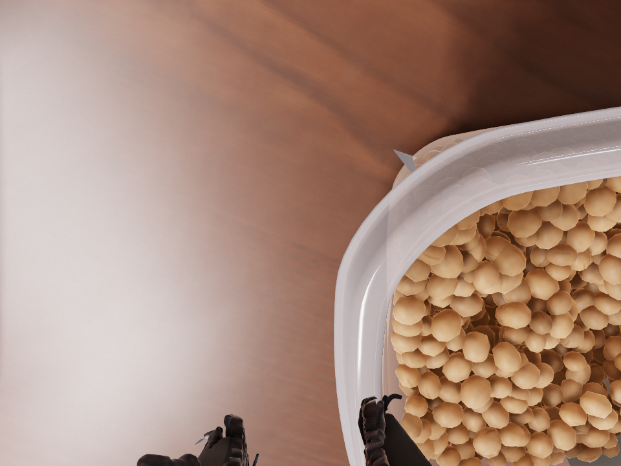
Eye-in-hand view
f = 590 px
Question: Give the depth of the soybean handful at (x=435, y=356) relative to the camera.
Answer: About 0.16 m.

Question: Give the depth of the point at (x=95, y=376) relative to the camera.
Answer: About 0.22 m.

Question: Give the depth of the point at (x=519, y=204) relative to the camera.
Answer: About 0.13 m.

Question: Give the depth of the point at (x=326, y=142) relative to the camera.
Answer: About 0.18 m.

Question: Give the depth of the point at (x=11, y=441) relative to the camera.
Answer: About 0.24 m.

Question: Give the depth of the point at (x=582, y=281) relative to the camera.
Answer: About 0.16 m.

